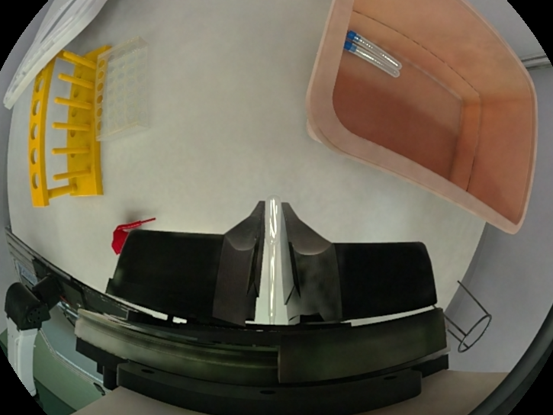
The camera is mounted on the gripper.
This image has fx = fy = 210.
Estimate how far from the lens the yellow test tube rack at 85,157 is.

Somewhere near 21.7 centimetres.

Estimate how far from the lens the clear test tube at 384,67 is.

Somewhere near 21.1 centimetres.

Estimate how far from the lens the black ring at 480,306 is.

Somewhere near 23.2 centimetres.

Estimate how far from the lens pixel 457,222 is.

Somewhere near 28.3 centimetres.

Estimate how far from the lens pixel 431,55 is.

Somewhere near 18.0 centimetres.

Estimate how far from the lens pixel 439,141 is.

Somewhere near 24.5 centimetres.

